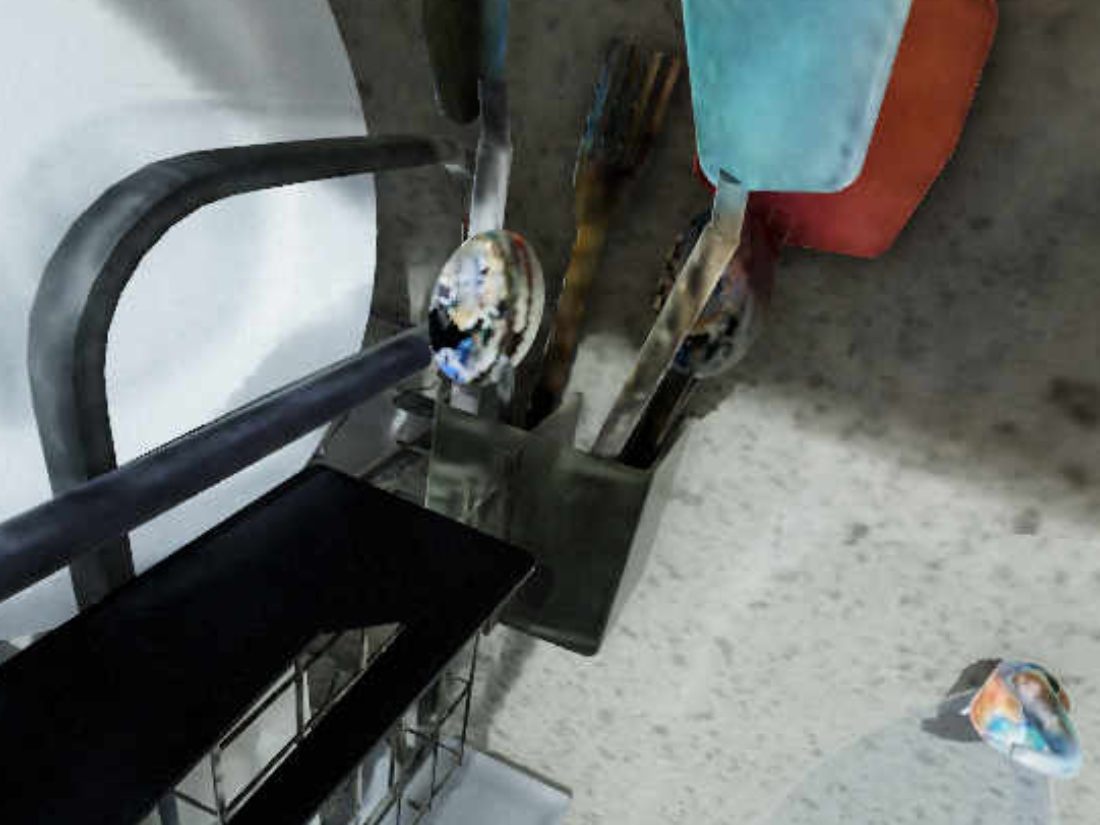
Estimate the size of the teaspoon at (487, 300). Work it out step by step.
Real span ≈ 5.5 cm
Edge pixels: (465, 385), (507, 229)
Apparent span = sqrt((507 - 465)^2 + (385 - 229)^2) = 162 px
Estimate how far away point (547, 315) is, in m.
0.30
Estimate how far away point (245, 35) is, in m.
0.22
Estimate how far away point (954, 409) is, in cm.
26.7
